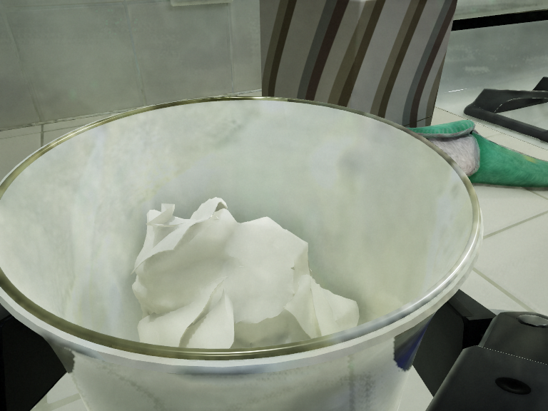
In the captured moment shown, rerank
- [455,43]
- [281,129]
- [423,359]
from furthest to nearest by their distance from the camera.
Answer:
[455,43] → [281,129] → [423,359]

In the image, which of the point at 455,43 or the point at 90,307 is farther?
the point at 455,43

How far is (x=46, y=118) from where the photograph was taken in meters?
0.43

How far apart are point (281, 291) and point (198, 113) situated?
2.25 inches

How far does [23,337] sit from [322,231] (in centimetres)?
8.5

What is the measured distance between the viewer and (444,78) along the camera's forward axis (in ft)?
1.75

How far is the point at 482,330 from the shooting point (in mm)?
69

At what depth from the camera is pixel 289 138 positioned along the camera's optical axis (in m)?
0.12

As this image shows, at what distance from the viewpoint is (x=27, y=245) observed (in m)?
0.07

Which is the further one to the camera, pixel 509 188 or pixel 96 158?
pixel 509 188

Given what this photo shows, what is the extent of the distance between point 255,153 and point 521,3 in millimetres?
503

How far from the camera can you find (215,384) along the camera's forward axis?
1.80 inches

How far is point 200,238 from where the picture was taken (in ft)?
0.30

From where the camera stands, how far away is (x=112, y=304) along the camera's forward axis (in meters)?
0.11

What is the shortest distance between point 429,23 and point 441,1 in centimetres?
1.7

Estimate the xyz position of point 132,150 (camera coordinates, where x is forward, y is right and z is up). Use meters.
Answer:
(0.108, -0.039, 0.015)

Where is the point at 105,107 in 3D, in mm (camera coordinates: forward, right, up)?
(451, -192, 112)
